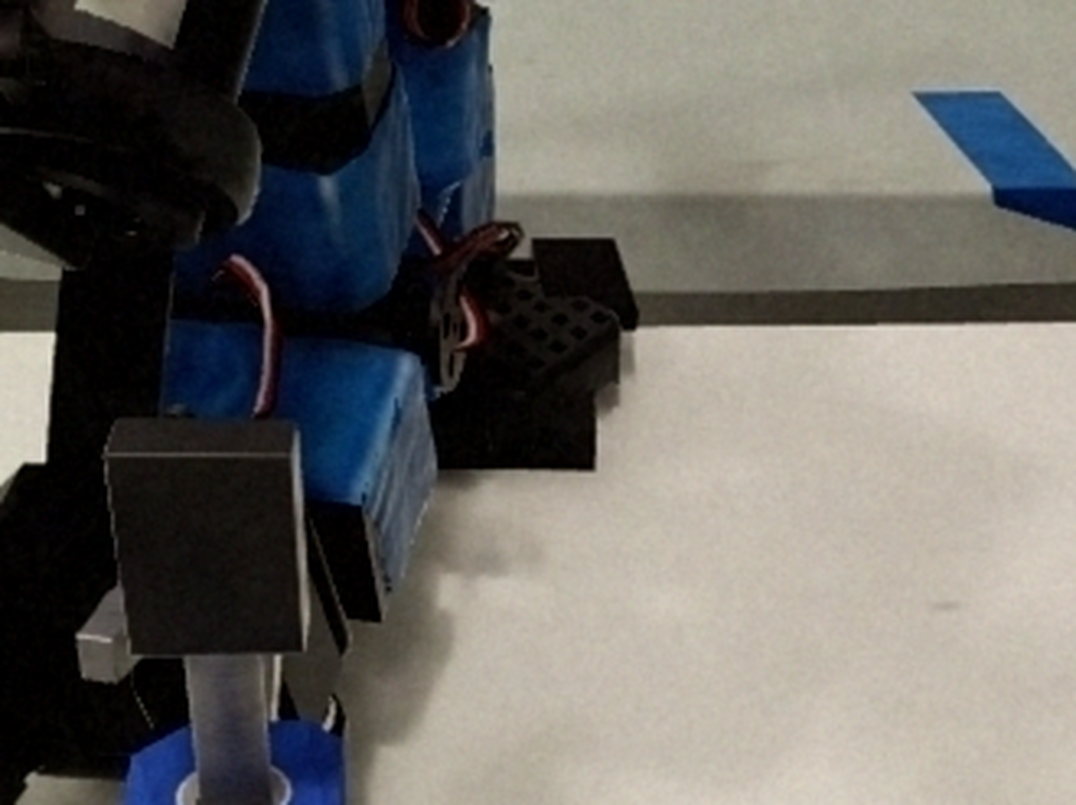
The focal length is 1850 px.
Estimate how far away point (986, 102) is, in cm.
71.2
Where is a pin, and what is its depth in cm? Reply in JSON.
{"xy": [197, 483], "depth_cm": 18.2}
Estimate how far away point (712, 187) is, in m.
0.621
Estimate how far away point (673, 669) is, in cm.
38.3
